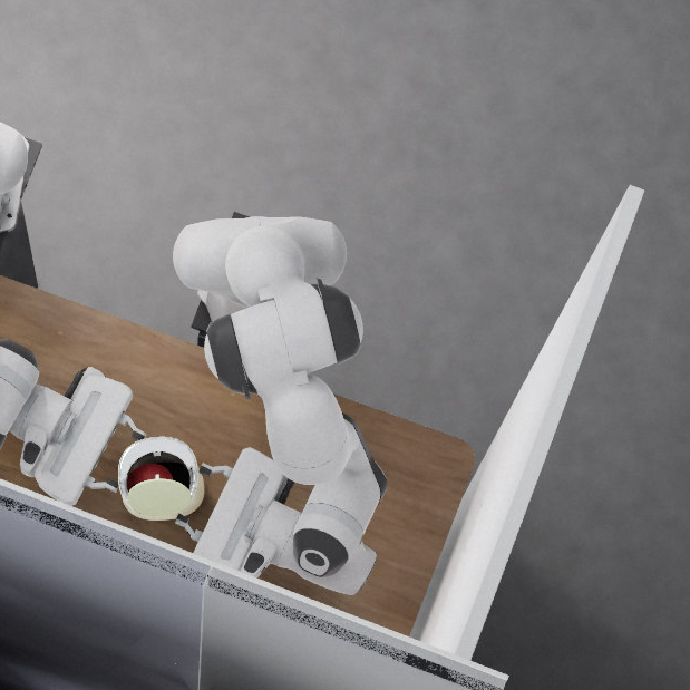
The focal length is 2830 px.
[request] How far away does the spot at <579, 446> sit from the point where this was shot in m?
[reply] 5.20
[request] distance camera the spot at <209, 38>
I need it in m.
[reply] 5.34
[request] Verify: the spot at <544, 83> has smaller depth from the camera than the cream colored bin near <166, 497>.
[reply] no
[request] Tell me the distance from the camera to the spot at <591, 494>. I need it in m.
[reply] 5.18
[request] So how far away from us is the spot at <91, 110> in this picture in m?
[reply] 5.30
